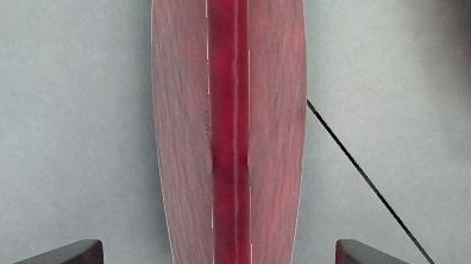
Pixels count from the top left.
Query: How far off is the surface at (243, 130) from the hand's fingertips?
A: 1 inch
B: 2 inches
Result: A
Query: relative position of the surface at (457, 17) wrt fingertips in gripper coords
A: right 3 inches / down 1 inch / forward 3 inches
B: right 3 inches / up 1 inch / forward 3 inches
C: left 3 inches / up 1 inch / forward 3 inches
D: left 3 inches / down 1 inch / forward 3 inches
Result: B
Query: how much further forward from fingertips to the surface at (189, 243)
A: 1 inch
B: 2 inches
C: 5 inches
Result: A
